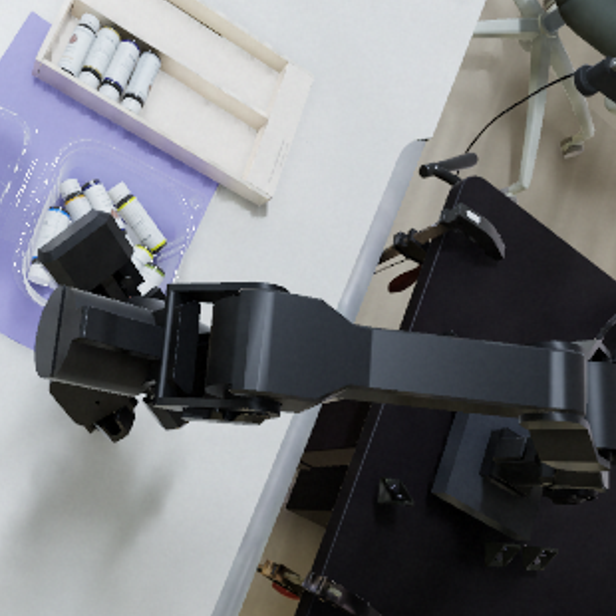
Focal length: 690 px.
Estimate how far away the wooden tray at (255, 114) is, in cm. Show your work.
True size ≈ 28.7 cm
Opposite edges: (64, 2), (294, 135)
Apparent size = √((294 - 64)² + (135 - 2)²) = 266 px
Depth = focal length × true size / apparent size = 690 × 28.7 / 266 = 74.4 cm
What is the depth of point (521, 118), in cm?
208.1
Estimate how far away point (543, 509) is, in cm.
91.6
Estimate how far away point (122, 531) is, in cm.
70.4
